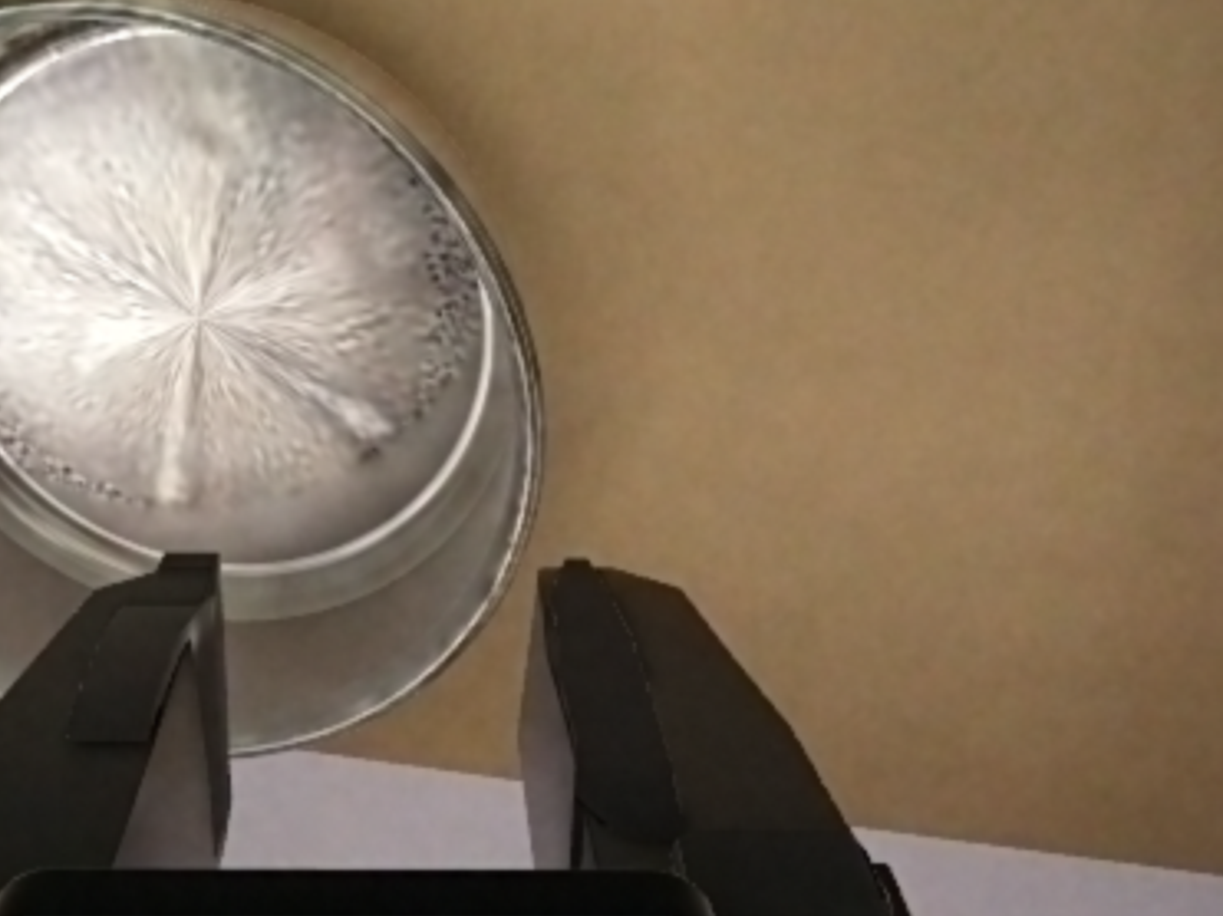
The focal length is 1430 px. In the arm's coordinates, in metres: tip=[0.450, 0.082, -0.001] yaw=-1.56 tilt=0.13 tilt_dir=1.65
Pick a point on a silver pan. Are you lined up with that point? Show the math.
Silver pan: pixel (232, 285)
Going straight down, the gripper lands at: (445, 363)
Error right in the image ≈ -0.028 m
Error up in the image ≈ 0.009 m
Image right, in the arm's axes = (cos(yaw), sin(yaw)) = (cos(-1.56), sin(-1.56)) = (0.011, -1.000)
Image up, in the arm's axes = (-sin(yaw), cos(yaw)) = (1.000, 0.011)
Move = error right · image right + error up · image up = -0.028 · (0.011, -1.000) + 0.009 · (1.000, 0.011) = (0.009, 0.028) m
New position = tip + move = (0.450, 0.082) + (0.009, 0.028) = (0.459, 0.110) m
Length of the move = √(0.009² + 0.028²) = 0.029 m
Lined up (within 0.02 m)? 0.029 ≥ 0.02, so no
